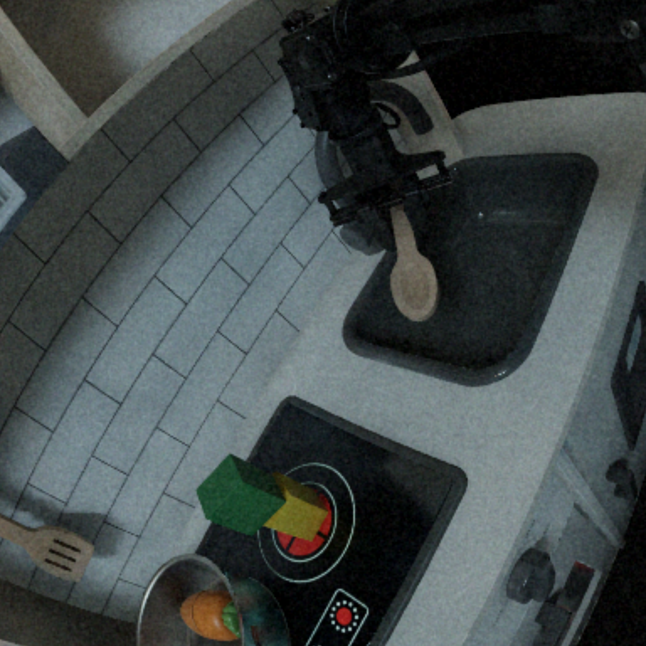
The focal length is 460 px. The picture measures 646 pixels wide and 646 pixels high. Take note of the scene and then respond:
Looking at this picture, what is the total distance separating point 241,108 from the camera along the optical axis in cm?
36.8

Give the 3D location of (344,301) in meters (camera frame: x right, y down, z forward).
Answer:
(0.020, -0.020, 0.433)

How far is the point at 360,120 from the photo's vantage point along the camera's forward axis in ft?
0.930

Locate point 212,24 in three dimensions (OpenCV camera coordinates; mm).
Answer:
(-78, -176, 237)

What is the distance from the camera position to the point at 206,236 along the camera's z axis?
37.4 cm

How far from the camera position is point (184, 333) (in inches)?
14.81

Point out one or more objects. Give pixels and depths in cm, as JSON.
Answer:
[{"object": "green block", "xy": [231, 492], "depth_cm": 25.8}, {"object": "oven door", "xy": [586, 555], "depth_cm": 38.8}, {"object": "yellow block", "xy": [310, 517], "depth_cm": 29.4}, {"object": "wooden spoon", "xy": [419, 275], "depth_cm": 33.4}]

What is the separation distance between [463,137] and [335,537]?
43.5 centimetres

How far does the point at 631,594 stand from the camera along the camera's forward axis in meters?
0.515

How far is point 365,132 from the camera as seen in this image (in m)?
0.280

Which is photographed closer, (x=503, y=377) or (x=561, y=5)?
(x=561, y=5)

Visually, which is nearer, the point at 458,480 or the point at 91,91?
the point at 458,480

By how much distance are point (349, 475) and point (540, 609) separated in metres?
0.213

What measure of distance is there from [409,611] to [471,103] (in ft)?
5.719

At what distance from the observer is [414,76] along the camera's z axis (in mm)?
399

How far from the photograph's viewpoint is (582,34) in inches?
3.76

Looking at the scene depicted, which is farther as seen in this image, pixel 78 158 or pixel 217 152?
pixel 217 152

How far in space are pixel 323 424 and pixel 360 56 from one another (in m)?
0.261
